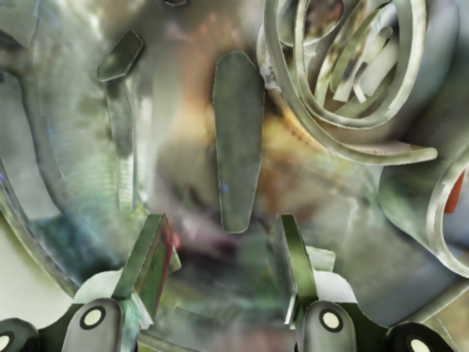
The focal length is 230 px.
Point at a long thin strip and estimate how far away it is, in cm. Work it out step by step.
Position in the image: (126, 167)
Edge pixels: (116, 80), (131, 209)
Size in pixels = √((131 - 116)² + (209 - 80)²) = 130 px
True size ≈ 7.9 cm
Distance from the camera = focal length × true size / size in pixels = 230 × 7.9 / 130 = 14.0 cm
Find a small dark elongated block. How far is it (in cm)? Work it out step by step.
Position in the image: (112, 67)
Edge pixels: (102, 81), (138, 37)
Size in pixels = √((138 - 102)² + (81 - 37)²) = 57 px
True size ≈ 3.2 cm
Distance from the camera = focal length × true size / size in pixels = 230 × 3.2 / 57 = 12.9 cm
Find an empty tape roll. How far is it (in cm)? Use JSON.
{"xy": [407, 12], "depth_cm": 10.1}
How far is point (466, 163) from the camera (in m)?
0.09
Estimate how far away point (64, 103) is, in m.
0.13
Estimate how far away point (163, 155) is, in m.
0.15
